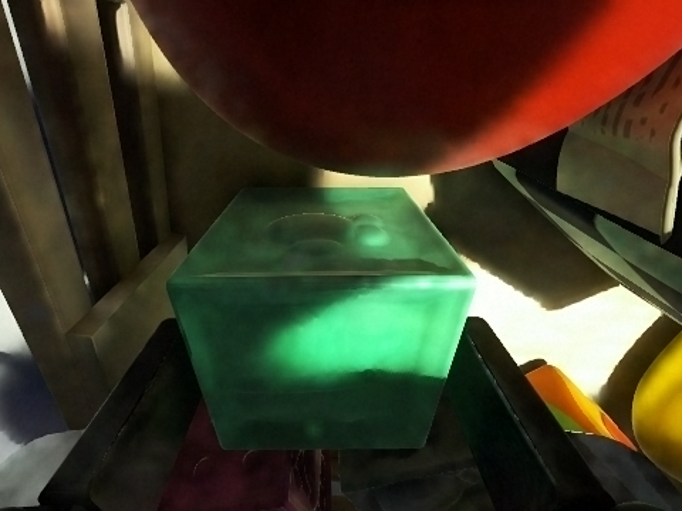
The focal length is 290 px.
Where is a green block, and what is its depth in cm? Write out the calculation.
Pixel: (326, 271)
Edges: (176, 318), (465, 318)
Size in the image = 465 − 176 = 289 px
Real size ≈ 5.3 cm
Distance = focal length × real size ÷ size in the image = 290 × 5.3 ÷ 289 = 5.3 cm
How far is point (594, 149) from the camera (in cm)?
4.9
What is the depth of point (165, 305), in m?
0.095
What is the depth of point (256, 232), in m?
0.070
